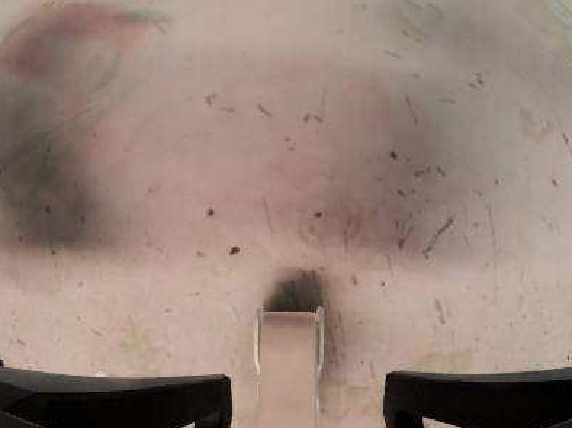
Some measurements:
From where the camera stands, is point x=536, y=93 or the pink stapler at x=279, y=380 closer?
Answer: the pink stapler at x=279, y=380
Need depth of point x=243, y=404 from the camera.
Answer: 14 centimetres
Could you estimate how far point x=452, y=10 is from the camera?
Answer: 19 centimetres
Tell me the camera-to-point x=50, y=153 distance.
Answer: 17 centimetres
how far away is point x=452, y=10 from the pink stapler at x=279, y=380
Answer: 24 centimetres
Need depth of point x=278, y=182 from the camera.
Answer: 16 centimetres
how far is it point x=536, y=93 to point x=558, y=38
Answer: 8 centimetres
